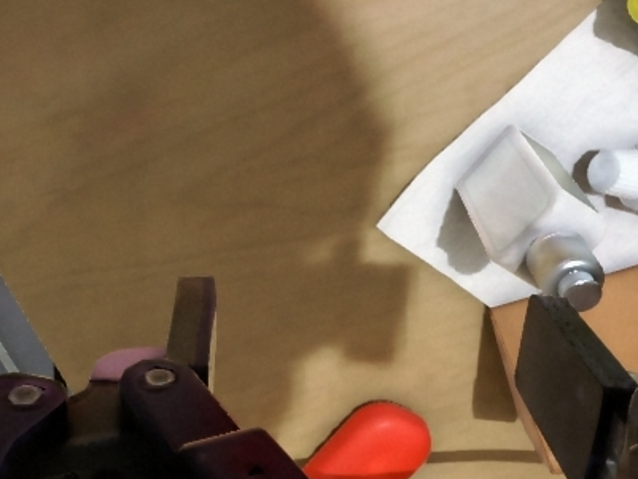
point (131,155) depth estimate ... 29.1 cm
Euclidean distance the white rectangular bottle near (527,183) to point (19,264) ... 19.3 cm
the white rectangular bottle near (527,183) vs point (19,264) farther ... point (19,264)
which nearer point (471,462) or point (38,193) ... point (38,193)
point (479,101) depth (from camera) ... 29.2 cm
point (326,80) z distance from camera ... 28.2 cm
